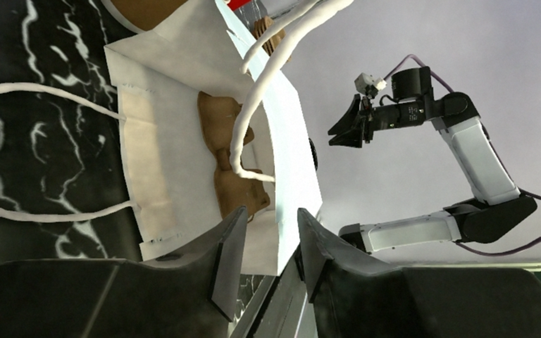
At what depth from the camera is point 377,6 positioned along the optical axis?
2.366 feet

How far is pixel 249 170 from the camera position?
1.138 feet

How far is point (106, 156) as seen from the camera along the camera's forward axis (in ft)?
0.598

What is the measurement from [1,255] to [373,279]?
7.45 inches

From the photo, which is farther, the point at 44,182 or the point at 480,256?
the point at 480,256

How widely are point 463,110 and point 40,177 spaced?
631 millimetres

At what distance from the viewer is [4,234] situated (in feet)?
0.405

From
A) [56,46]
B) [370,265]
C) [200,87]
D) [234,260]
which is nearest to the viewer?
[370,265]

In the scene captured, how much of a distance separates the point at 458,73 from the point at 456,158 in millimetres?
384

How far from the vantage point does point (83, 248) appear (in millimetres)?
155

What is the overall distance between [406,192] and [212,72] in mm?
800

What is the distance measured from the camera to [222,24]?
0.609ft

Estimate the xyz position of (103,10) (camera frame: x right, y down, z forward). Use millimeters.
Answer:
(-158, -150, 205)

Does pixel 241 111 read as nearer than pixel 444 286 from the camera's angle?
No

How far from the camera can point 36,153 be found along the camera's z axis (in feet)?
0.468

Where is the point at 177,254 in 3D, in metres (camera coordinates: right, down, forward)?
(-0.033, 0.030, 0.076)

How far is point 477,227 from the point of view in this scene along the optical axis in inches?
17.24
